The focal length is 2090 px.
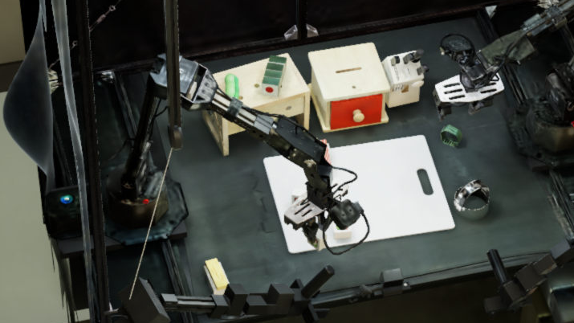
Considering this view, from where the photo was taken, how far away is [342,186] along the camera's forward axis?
4.27 metres

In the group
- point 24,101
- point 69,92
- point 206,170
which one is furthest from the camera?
point 206,170

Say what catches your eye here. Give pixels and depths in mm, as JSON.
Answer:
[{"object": "wooden box", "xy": [339, 104], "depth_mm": 4561}, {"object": "metal container", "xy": [459, 210], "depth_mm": 4450}]

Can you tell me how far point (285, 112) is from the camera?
4.56 meters

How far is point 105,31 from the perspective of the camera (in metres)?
4.66

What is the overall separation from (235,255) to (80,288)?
0.90 meters

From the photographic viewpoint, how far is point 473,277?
437.0cm

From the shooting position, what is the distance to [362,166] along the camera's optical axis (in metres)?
4.55

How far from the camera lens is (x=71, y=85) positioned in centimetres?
381.4

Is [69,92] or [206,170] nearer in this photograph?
[69,92]

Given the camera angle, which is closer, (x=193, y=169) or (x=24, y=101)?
(x=24, y=101)

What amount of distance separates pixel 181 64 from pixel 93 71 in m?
0.64

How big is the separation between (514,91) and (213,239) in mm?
790

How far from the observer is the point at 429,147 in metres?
4.60

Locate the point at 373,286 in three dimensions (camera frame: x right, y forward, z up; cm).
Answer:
(17.8, 429.9, -25.7)

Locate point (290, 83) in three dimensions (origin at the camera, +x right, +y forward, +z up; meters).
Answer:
(0.007, 4.548, 0.169)

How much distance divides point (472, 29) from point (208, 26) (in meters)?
0.62

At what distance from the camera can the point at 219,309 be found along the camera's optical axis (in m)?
3.90
